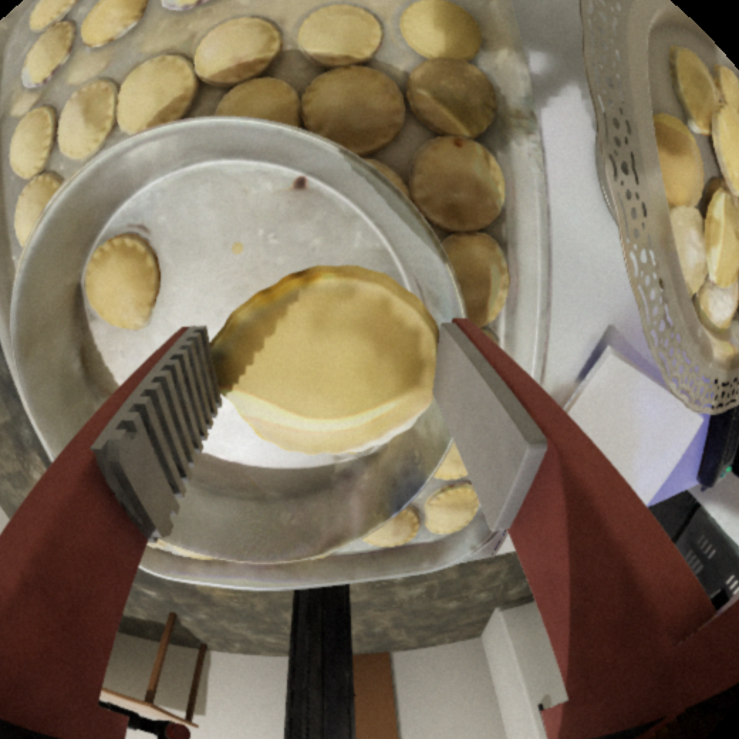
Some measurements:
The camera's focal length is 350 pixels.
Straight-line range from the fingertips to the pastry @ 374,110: 15.6 centimeters.
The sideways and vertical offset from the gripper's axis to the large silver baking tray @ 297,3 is 1.8 centimeters left and 16.9 centimeters up.
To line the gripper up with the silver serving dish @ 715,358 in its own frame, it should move 21.2 centimeters right and 1.2 centimeters down.
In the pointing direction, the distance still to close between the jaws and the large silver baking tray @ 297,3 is 14.5 centimeters.
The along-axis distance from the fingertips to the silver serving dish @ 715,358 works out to 2.9 centimeters.
